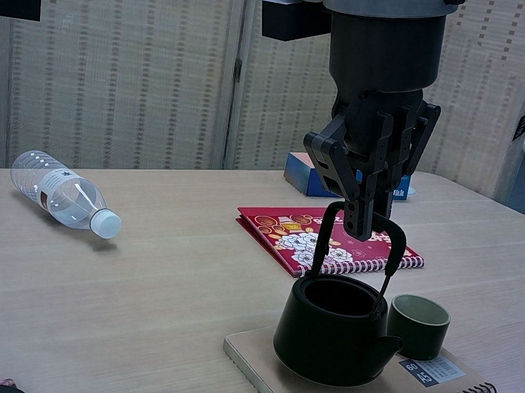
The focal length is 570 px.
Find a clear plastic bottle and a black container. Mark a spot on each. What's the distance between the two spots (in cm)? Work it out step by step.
Clear plastic bottle: at (39, 170), depth ≈ 71.7 cm
Black container: at (330, 352), depth ≈ 44.0 cm
Difference across the image ≈ 36.4 cm
Depth difference = 71.7 − 44.0 = 27.7 cm
Distance = √(difference across the image² + depth difference²) = √(36.4² + 27.7²) = 45.7 cm
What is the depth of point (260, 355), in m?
0.50
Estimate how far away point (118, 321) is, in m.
0.53
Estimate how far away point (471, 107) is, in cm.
124.9
